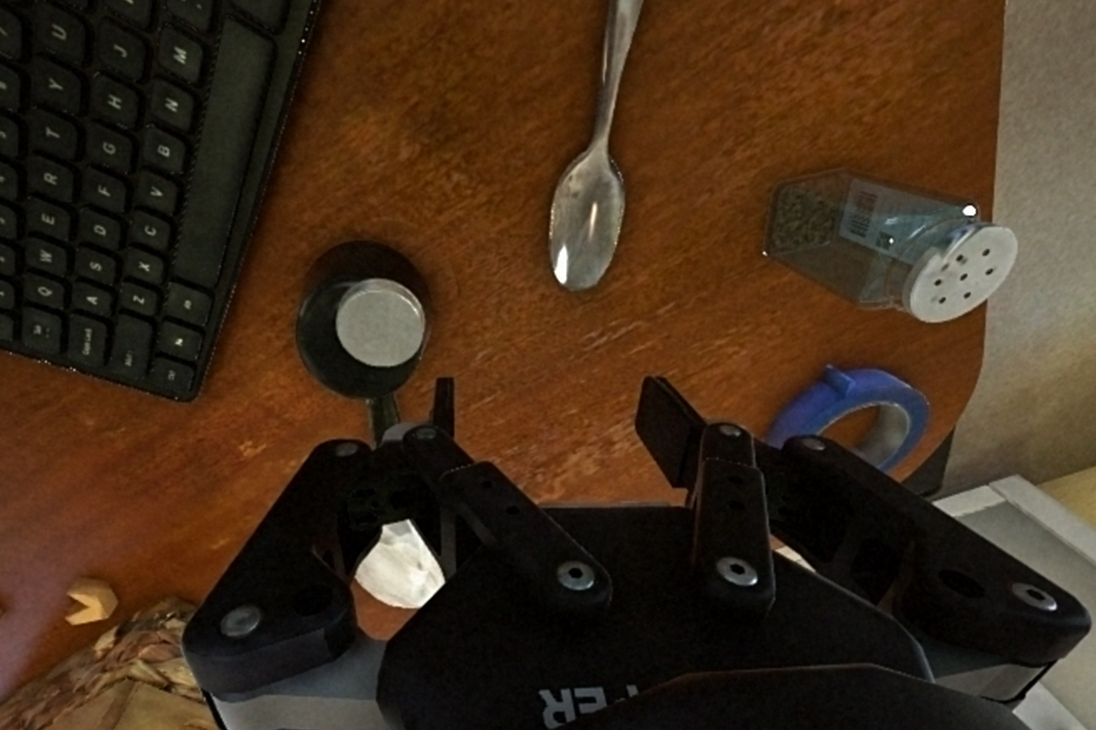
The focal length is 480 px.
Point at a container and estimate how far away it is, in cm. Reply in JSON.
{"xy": [933, 231], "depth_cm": 19.2}
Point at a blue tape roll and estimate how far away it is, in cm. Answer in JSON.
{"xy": [893, 421], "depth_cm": 36.5}
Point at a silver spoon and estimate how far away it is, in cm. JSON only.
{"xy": [577, 236], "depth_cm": 26.5}
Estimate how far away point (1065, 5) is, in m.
0.872
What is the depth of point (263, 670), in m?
0.068
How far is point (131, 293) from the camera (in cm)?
24.3
